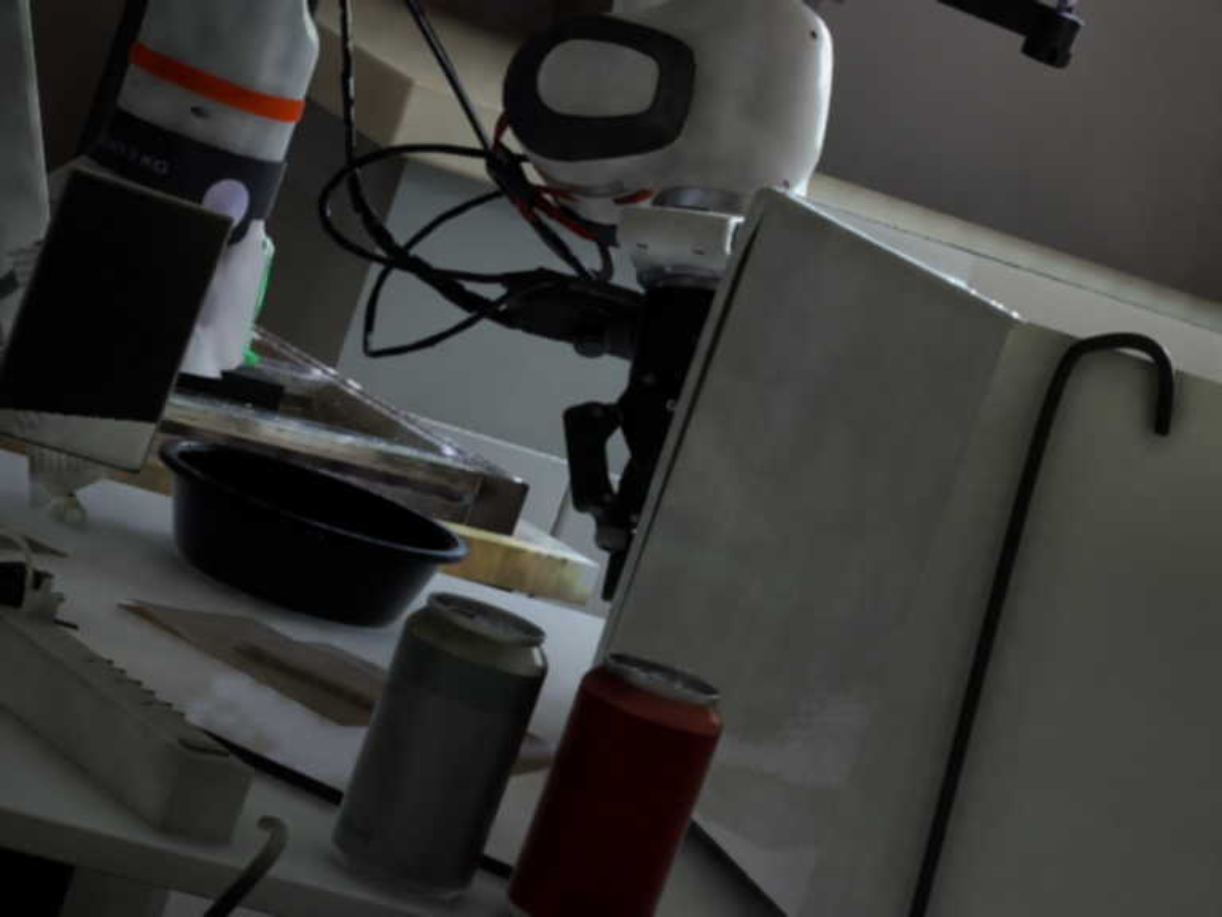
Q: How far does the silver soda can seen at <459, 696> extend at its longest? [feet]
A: 0.4 ft.
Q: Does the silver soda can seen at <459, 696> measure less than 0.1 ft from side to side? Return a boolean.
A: False
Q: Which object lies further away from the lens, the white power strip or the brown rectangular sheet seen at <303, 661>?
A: The brown rectangular sheet.
